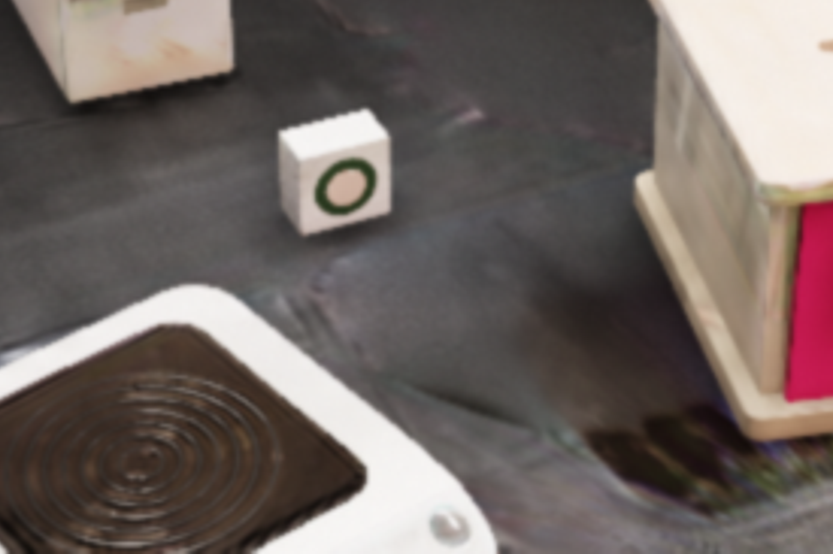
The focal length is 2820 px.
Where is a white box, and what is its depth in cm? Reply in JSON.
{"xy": [355, 164], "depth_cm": 106.2}
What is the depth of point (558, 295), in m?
1.036
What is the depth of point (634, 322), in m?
1.021
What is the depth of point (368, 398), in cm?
98.9
